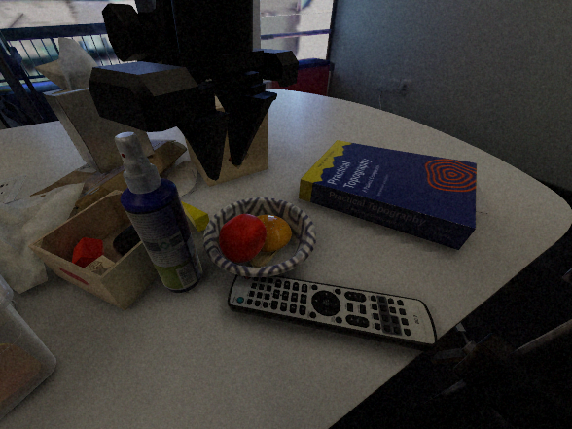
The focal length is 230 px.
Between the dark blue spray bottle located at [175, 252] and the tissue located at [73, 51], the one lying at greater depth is the tissue.
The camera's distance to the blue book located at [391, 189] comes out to 39 centimeters.
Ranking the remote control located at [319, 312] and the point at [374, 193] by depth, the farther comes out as the point at [374, 193].
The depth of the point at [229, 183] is 47 centimeters.
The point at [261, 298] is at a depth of 25 centimeters.
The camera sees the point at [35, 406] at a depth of 17 centimeters.
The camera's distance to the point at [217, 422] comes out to 18 centimeters.
